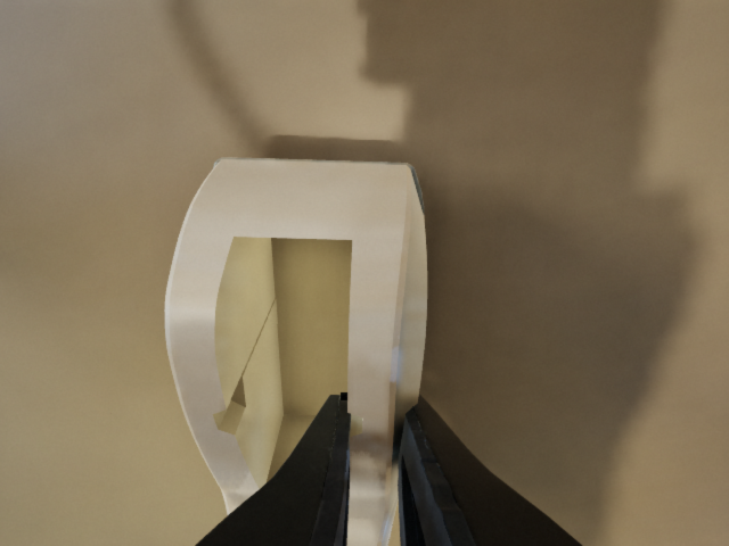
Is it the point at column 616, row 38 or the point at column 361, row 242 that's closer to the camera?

the point at column 361, row 242

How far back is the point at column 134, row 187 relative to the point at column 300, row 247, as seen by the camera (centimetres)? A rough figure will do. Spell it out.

four centimetres

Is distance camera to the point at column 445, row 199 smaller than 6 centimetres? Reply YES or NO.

NO

